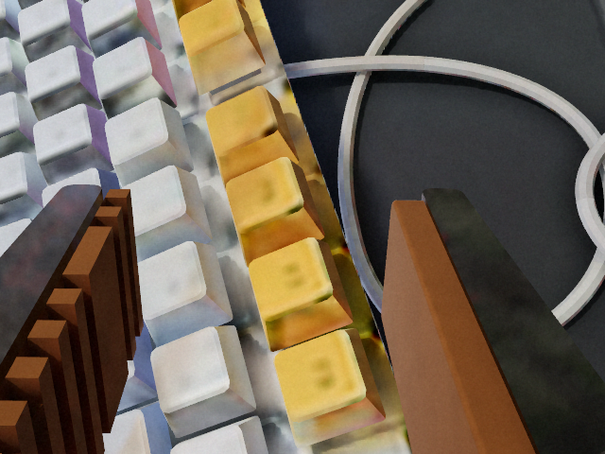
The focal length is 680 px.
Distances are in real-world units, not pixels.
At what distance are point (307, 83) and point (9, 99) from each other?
0.075 meters

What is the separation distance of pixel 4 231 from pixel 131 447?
0.193 ft

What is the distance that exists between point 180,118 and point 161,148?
0.015m

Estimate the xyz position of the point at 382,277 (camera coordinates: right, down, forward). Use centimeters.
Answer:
(1.8, 1.2, 15.6)

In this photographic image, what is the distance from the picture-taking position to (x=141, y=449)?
120 millimetres

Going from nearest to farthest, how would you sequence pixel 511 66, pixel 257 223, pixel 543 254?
1. pixel 257 223
2. pixel 543 254
3. pixel 511 66

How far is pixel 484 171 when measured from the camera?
161mm

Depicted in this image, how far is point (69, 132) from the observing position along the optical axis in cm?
15.3

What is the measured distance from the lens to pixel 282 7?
194 mm

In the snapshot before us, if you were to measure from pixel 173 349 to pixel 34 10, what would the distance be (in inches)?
3.97

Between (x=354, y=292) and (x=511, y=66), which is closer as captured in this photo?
(x=354, y=292)

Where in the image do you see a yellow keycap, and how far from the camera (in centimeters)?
[340,367], 11.3 centimeters

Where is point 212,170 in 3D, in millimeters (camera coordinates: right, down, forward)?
(-20, -13, 153)

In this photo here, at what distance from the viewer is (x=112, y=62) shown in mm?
155

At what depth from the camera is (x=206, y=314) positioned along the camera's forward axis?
13.0 centimetres

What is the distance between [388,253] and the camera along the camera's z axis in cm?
6.9

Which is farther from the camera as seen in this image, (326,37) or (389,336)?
(326,37)

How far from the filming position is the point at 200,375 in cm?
12.0
